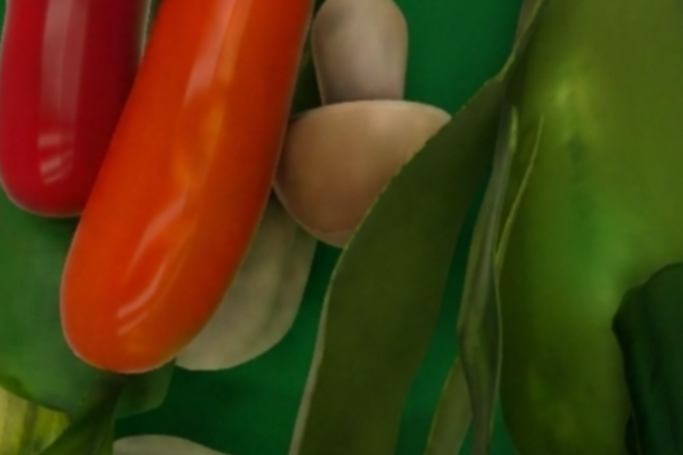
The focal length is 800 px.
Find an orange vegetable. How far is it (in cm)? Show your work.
Pixel: (156, 240)
Opposite edges: (62, 278), (198, 334)
Span in pixels = sqrt((198 - 62)**2 + (334 - 278)**2) = 147 px
Real span ~ 3.3 cm
Distance = focal length * real span / span in pixels = 800 * 3.3 / 147 = 18.0 cm
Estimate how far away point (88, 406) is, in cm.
18.4
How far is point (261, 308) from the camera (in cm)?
22.2
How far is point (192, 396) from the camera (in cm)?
29.1
